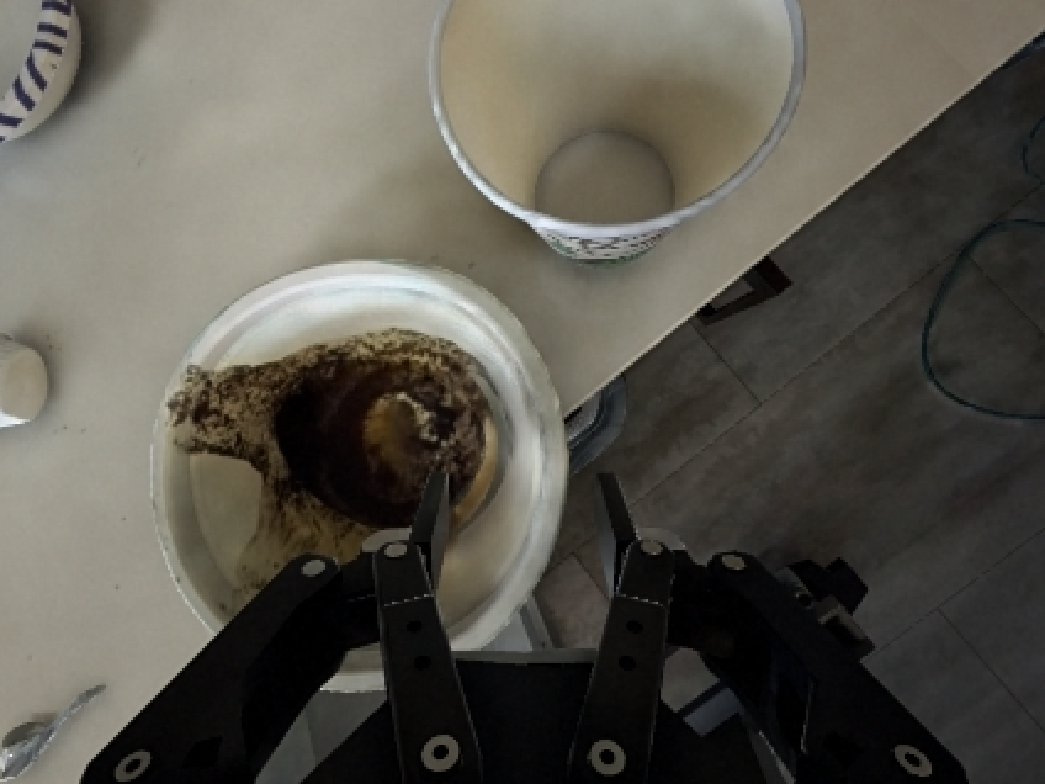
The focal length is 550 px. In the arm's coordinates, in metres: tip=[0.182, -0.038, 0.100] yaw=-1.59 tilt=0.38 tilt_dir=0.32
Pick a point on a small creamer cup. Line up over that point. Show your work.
Small creamer cup: at (18, 380)
Going straight down, the gripper lands at: (528, 485)
Offset right in the image ≈ -0.248 m
Offset up in the image ≈ 0.036 m
Image right, in the arm's axes = (cos(yaw), sin(yaw)) = (cos(-1.59), sin(-1.59)) = (-0.019, -1.000)
Image up, in the arm's axes = (-sin(yaw), cos(yaw)) = (1.000, -0.019)
Move = offset right × image right + offset up × image up = -0.248 × (-0.019, -1.000) + 0.036 × (1.000, -0.019) = (0.041, 0.247) m
New position = tip + move = (0.182, -0.038) + (0.041, 0.247) = (0.223, 0.209) m
Length of the move = √(0.041² + 0.247²) = 0.250 m
Already lined up (within 0.02 m)? 0.250 ≥ 0.02, so no
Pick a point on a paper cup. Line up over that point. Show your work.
Paper cup: at (642, 72)
Going straight down, the gripper lands at: (528, 485)
Offset right in the image ≈ 0.041 m
Offset up in the image ≈ 0.147 m
Image right, in the arm's axes = (cos(yaw), sin(yaw)) = (cos(-1.59), sin(-1.59)) = (-0.019, -1.000)
Image up, in the arm's axes = (-sin(yaw), cos(yaw)) = (1.000, -0.019)
Move = offset right × image right + offset up × image up = 0.041 × (-0.019, -1.000) + 0.147 × (1.000, -0.019) = (0.146, -0.044) m
New position = tip + move = (0.182, -0.038) + (0.146, -0.044) = (0.328, -0.082) m
Length of the move = √(0.146² + (-0.044)²) = 0.152 m
Already lined up (within 0.02 m)? 0.152 ≥ 0.02, so no
